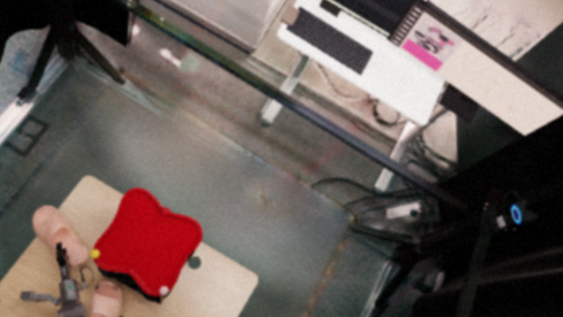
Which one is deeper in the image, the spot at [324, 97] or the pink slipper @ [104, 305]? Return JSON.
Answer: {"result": "spot at [324, 97]"}
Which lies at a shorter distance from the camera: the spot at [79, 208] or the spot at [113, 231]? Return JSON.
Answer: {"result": "spot at [113, 231]"}
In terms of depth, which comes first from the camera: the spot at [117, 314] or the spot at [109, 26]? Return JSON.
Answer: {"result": "spot at [117, 314]"}
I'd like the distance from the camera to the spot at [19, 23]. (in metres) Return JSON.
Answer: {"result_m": 2.92}
